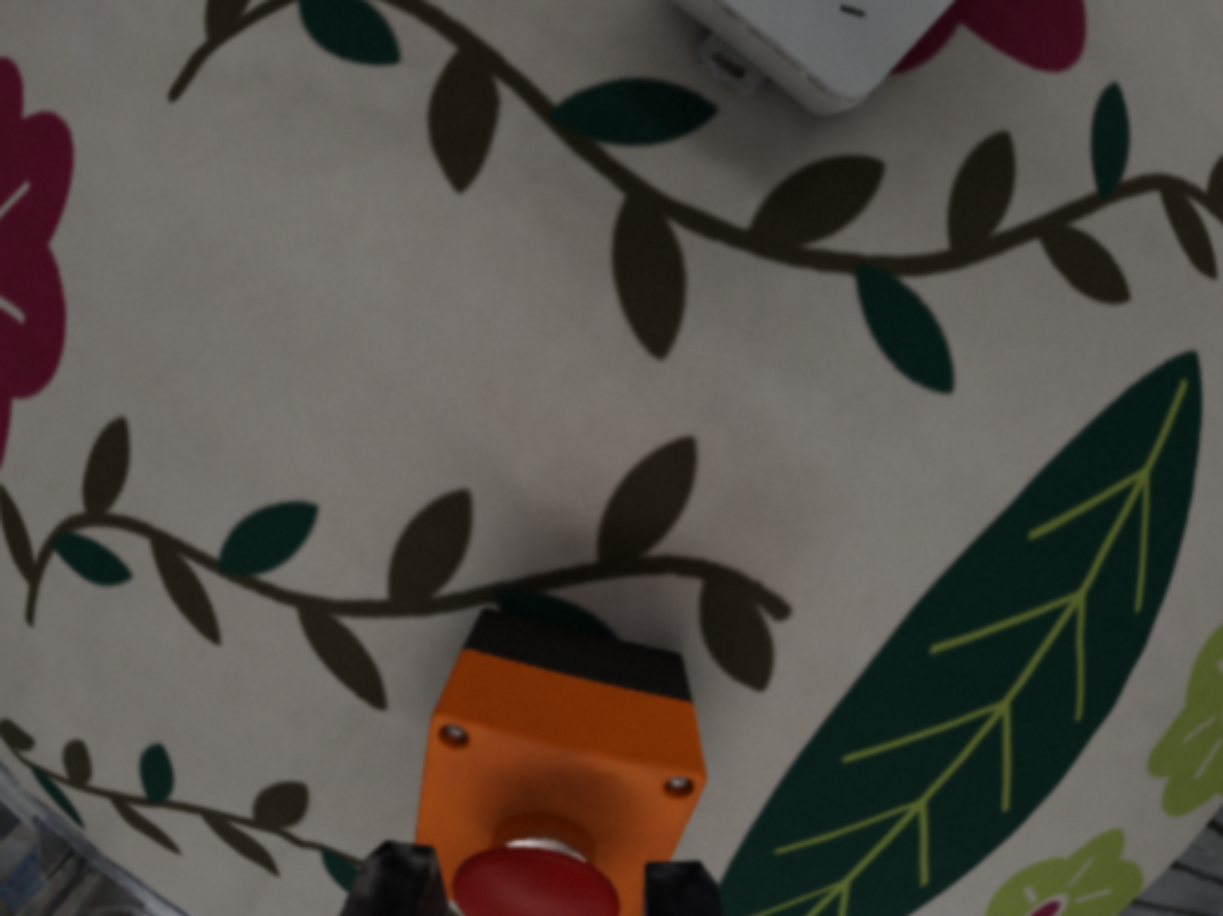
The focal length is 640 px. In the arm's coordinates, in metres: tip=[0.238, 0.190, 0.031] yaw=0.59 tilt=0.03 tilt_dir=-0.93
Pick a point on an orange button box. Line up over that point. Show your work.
Orange button box: pixel (534, 770)
Spot straight below the gripper: (581, 594)
Error right in the image ≈ -0.010 m
Error up in the image ≈ -0.022 m
Image right, in the arm's axes = (cos(yaw), sin(yaw)) = (cos(0.59), sin(0.59)) = (0.831, 0.556)
Image up, in the arm's axes = (-sin(yaw), cos(yaw)) = (-0.556, 0.831)
Move = error right × image right + error up × image up = -0.010 × (0.831, 0.556) + (-0.022) × (-0.556, 0.831) = (0.004, -0.024) m
Goal = tip + move = (0.238, 0.190) + (0.004, -0.024) = (0.242, 0.166) m
Distance to move = √(0.004² + (-0.024)²) = 0.024 m
Lined up before the move (within 0.02 m)? 0.024 ≥ 0.02, so no
